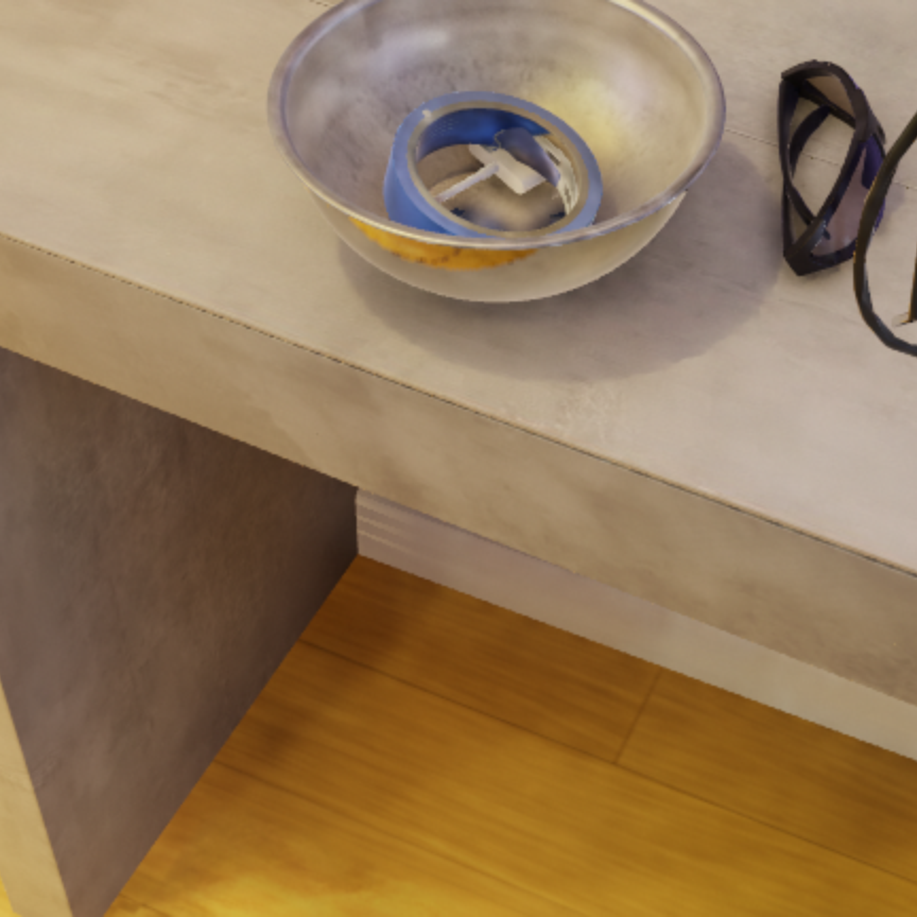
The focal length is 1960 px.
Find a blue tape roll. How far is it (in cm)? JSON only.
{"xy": [561, 153], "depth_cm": 89.3}
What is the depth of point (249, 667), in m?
1.60
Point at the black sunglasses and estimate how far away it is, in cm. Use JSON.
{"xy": [835, 228], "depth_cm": 87.6}
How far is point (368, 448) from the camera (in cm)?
88.4
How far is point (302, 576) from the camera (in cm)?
163.9
